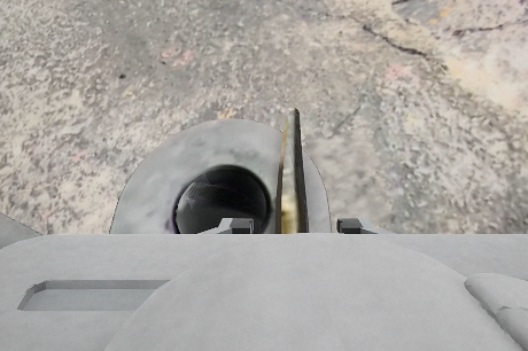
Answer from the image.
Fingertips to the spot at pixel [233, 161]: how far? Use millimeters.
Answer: 99 millimetres
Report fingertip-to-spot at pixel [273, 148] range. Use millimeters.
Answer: 99 millimetres
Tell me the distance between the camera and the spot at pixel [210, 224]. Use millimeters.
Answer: 336 millimetres
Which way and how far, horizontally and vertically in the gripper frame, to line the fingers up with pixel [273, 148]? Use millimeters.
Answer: 12 millimetres to the left / 29 millimetres up
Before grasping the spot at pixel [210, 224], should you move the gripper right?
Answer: no
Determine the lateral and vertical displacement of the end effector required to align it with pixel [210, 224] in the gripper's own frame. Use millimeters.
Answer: 66 millimetres to the left / 41 millimetres down
